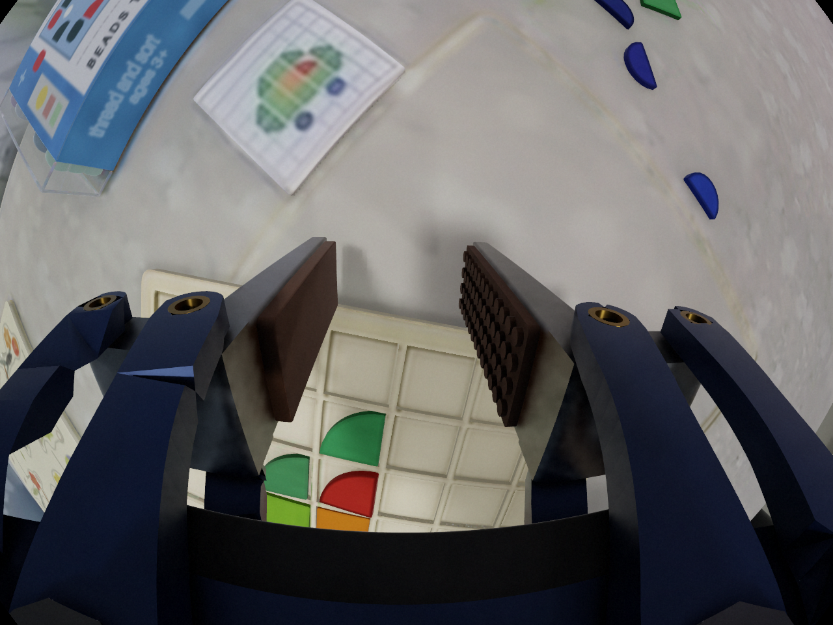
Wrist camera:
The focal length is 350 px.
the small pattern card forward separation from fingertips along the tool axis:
46 mm
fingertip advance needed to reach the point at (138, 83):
47 mm
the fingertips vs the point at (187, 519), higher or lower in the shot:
higher
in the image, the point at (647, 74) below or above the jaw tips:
above
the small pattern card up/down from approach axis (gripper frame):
up 60 mm
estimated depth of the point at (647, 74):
107 mm
